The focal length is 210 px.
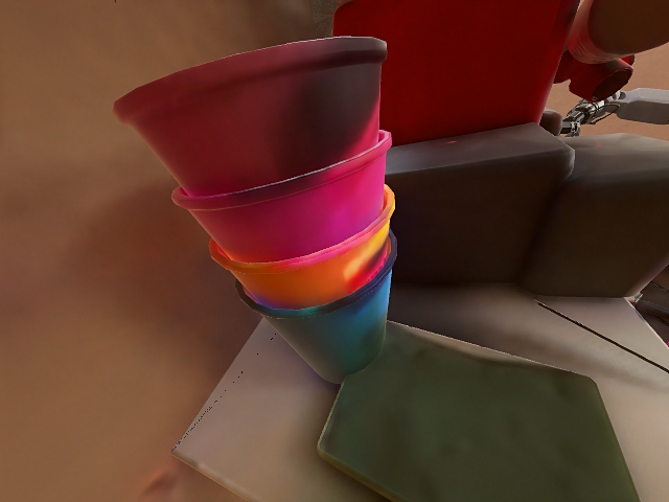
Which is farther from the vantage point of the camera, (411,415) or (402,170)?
(402,170)

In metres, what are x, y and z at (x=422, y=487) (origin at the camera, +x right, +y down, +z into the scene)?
(0.038, 0.101, 0.089)

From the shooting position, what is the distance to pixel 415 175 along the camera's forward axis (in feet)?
0.48

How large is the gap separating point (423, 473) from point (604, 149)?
228 millimetres

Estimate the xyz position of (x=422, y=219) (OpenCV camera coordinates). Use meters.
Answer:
(0.068, -0.024, 0.161)

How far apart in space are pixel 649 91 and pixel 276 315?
1439 millimetres

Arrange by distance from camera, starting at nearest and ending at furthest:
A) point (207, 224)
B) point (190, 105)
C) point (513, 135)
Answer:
point (190, 105)
point (207, 224)
point (513, 135)

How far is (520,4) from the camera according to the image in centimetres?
14.4

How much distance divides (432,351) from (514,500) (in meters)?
0.06

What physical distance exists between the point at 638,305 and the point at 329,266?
28.20 inches

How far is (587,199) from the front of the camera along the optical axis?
0.12 m

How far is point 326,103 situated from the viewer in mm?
50

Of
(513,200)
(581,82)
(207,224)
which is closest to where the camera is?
(207,224)

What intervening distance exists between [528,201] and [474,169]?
0.04 metres

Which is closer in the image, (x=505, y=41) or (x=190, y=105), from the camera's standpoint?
(x=190, y=105)

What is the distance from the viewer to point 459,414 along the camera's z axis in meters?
0.11

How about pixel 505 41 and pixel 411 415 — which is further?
pixel 505 41

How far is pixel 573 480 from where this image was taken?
0.274ft

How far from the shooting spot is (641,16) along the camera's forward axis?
12.9cm

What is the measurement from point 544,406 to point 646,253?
11.8cm

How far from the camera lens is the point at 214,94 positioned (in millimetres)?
43

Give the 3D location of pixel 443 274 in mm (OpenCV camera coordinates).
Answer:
(98, 21, 188)

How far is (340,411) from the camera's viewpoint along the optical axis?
4.59 inches
